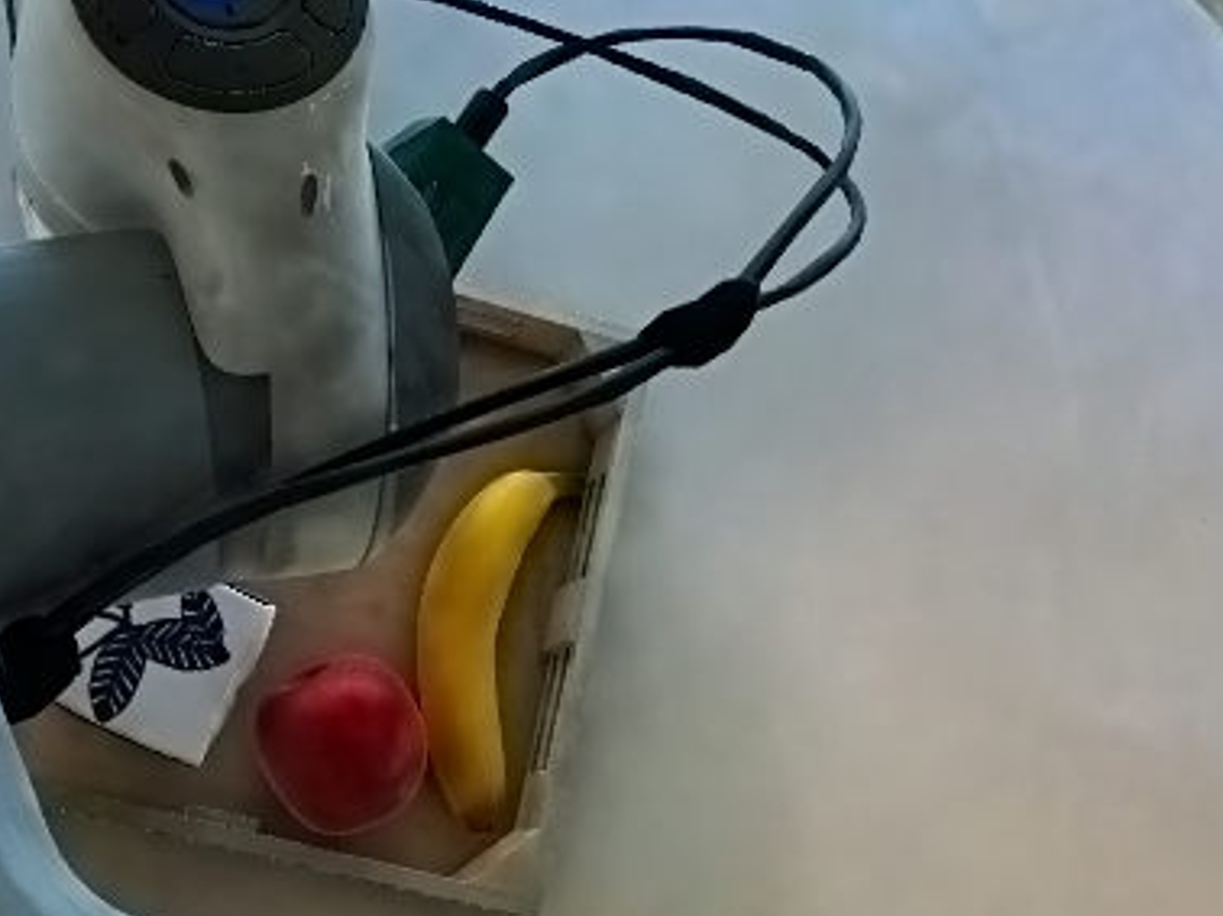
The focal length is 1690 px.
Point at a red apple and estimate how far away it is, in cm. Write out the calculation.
Location: (344, 775)
Endpoints: (306, 670), (381, 820)
Apparent size = sqrt((381 - 306)**2 + (820 - 670)**2) = 168 px
Physical size ~ 7.7 cm
Distance = focal length * physical size / apparent size = 1690 * 7.7 / 168 = 77.5 cm
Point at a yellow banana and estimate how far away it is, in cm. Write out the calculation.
Location: (457, 746)
Endpoints: (442, 785), (522, 473)
Apparent size = sqrt((522 - 442)**2 + (785 - 473)**2) = 322 px
Physical size ~ 15.2 cm
Distance = focal length * physical size / apparent size = 1690 * 15.2 / 322 = 79.8 cm
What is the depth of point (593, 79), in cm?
91.9
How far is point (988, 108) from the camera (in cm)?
96.8
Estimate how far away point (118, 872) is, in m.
0.772
